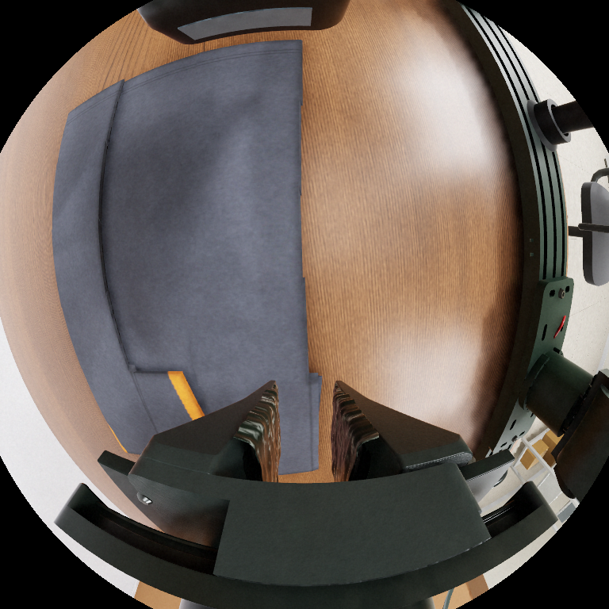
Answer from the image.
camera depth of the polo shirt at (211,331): 15 cm.
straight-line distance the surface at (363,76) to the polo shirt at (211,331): 22 cm.
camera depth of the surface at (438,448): 4 cm.
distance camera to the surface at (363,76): 11 cm.
